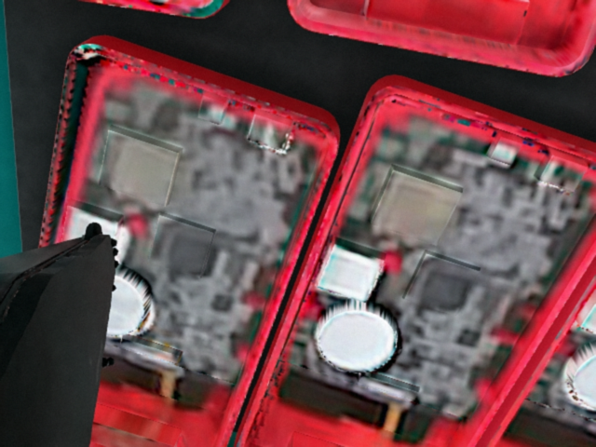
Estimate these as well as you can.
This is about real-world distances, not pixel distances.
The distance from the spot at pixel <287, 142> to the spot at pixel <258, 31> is 3 centimeters.
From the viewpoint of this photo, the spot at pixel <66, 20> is 16 centimeters away.
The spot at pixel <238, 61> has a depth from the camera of 16 centimeters.
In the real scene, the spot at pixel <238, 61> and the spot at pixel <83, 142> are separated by 4 centimeters, point to point.
